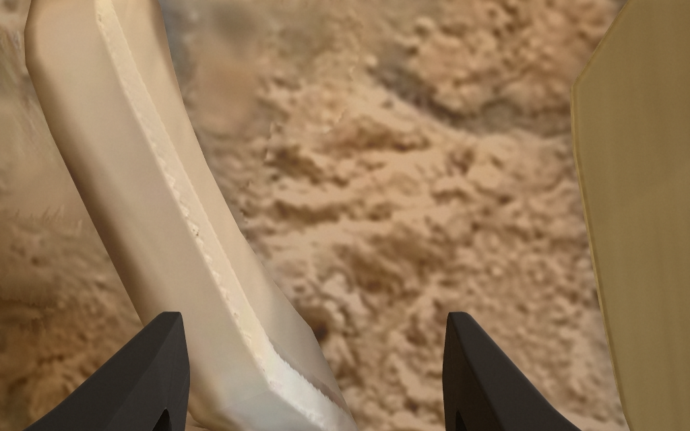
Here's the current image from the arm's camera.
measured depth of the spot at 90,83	16.8 cm
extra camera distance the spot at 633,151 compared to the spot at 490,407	6.9 cm
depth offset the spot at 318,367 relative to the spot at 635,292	3.2 cm
